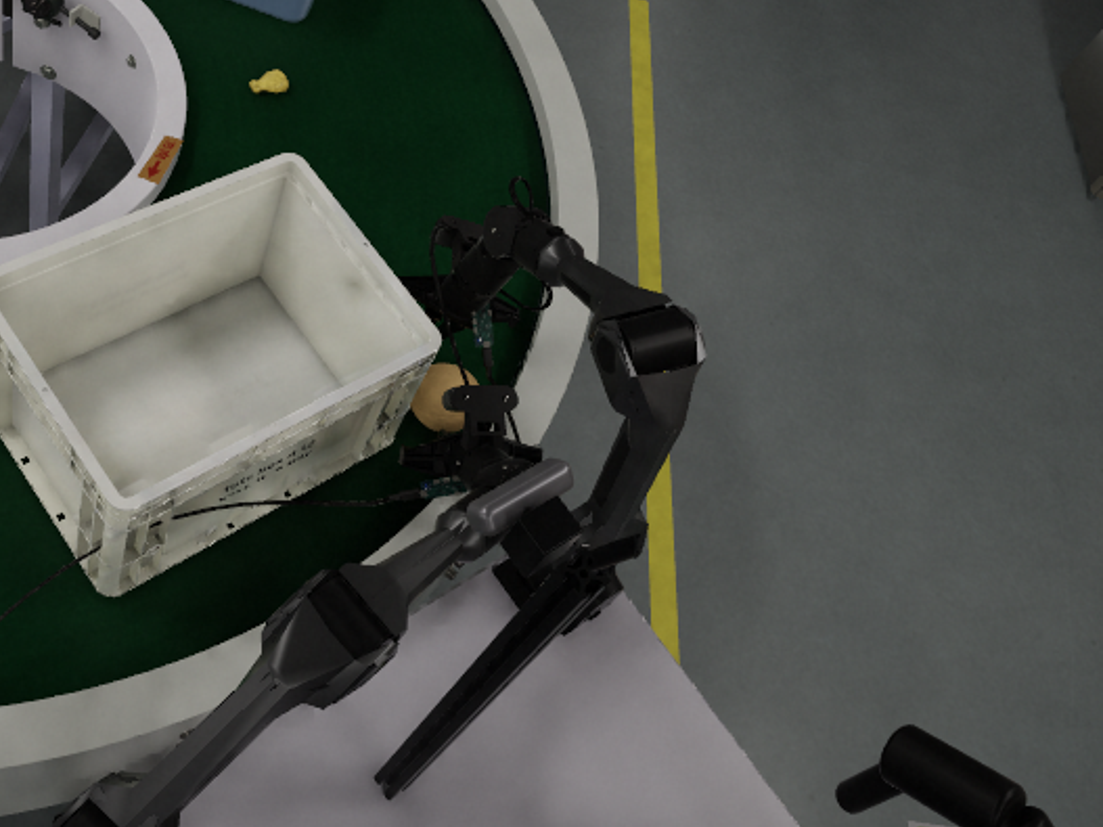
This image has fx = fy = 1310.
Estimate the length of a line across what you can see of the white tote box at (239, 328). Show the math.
Real size ≈ 46.1 cm
Edges: (12, 455), (376, 252)
Apparent size = √((376 - 12)² + (455 - 252)²) = 417 px
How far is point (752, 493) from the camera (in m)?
2.70
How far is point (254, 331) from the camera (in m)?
1.62
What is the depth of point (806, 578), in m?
2.62
